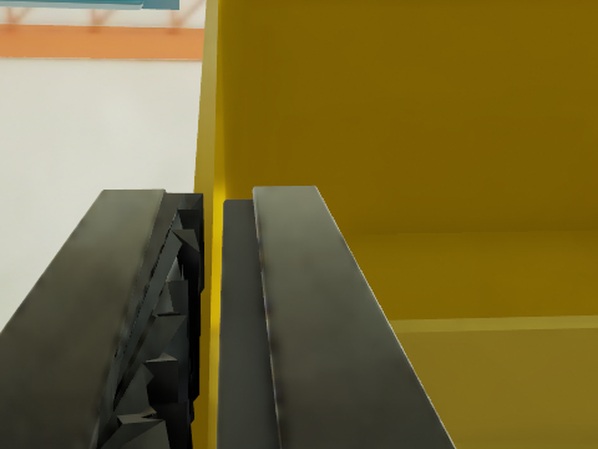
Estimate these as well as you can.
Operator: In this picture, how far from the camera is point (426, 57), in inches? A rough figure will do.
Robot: around 8in
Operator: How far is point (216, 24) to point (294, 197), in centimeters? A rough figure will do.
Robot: around 8cm
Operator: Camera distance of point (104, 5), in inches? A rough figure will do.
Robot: around 22in
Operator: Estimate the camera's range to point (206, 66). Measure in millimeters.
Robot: around 131mm
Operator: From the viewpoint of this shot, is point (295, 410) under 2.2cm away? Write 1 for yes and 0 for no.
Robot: 0
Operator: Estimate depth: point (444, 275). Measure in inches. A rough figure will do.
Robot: around 9in
